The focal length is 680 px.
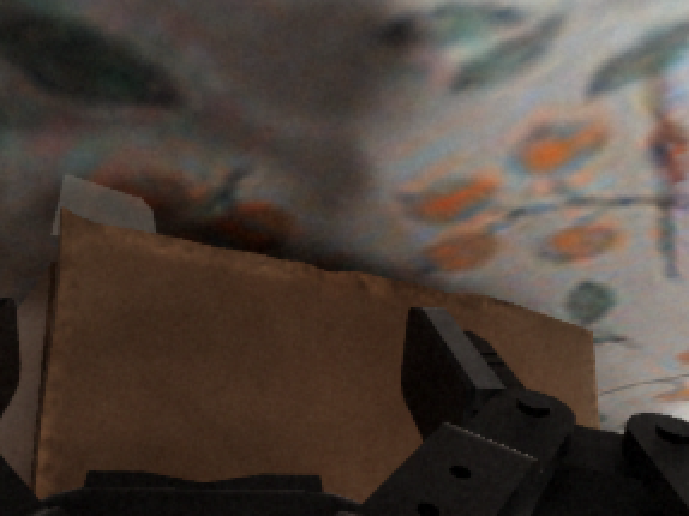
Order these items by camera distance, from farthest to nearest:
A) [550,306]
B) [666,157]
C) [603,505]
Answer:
[550,306] → [666,157] → [603,505]

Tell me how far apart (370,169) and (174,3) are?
6.2 centimetres

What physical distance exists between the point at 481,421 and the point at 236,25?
3.06 inches

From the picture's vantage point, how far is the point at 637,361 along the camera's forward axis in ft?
0.908

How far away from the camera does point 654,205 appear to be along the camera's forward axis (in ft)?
0.603

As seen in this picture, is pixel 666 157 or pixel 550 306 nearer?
pixel 666 157

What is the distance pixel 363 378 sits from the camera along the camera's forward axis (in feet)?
0.610

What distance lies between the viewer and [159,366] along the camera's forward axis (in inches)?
5.98

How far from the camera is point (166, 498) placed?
8.3cm

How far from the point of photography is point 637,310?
0.783 ft

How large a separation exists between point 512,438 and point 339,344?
0.274 ft

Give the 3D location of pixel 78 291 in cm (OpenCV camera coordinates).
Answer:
(-5.9, 0.7, 14.4)

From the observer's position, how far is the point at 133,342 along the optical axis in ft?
0.490

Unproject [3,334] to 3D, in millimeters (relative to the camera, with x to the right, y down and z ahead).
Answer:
(-70, 16, 131)

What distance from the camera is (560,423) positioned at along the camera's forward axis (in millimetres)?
109

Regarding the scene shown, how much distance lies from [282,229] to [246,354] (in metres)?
0.034

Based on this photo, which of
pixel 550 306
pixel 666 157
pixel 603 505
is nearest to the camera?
pixel 603 505

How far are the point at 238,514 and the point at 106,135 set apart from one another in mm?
90

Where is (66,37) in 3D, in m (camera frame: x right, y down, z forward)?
(-0.051, -0.040, 0.117)

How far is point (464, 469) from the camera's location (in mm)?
87

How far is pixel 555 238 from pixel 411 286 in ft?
0.132
